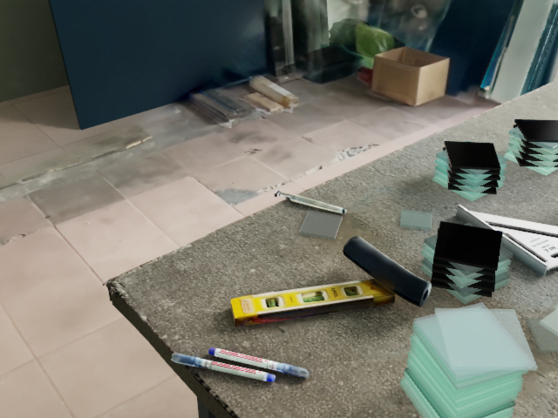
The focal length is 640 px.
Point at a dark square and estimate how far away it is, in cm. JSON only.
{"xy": [472, 252], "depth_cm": 93.0}
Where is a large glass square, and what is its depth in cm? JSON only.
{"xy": [488, 350], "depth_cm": 71.1}
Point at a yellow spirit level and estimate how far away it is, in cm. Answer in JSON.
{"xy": [314, 299], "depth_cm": 91.6}
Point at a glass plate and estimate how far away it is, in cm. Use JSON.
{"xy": [425, 380], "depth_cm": 75.5}
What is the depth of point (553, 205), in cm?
115.1
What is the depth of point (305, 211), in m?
1.129
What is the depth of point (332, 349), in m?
0.850
